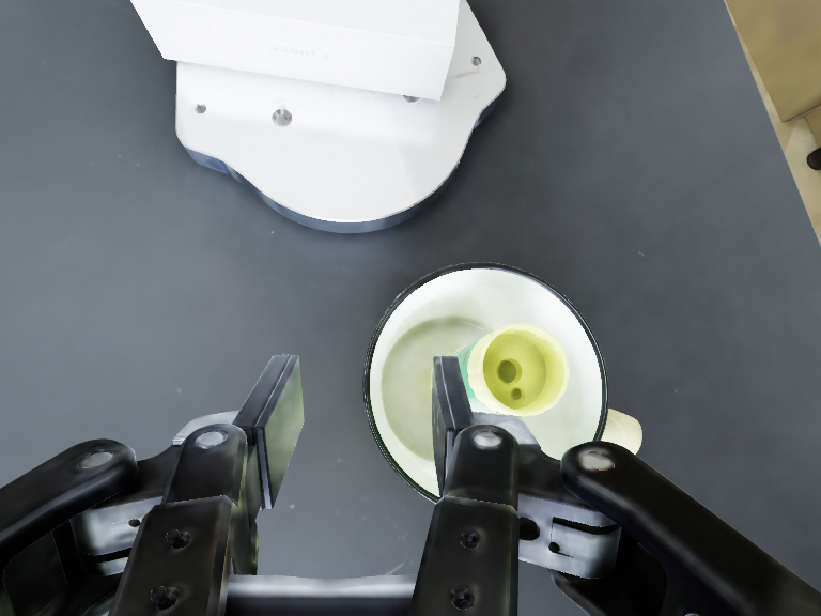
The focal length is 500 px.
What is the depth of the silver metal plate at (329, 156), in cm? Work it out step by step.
Actual span ≈ 17.4 cm
Edge pixels: (197, 162), (499, 98)
Span in pixels = √((499 - 197)² + (162 - 98)²) = 309 px
Depth = focal length × actual span / span in pixels = 500 × 17.4 / 309 = 28.2 cm
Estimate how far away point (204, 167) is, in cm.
28.7
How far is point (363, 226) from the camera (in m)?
0.28
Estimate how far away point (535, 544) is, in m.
0.09
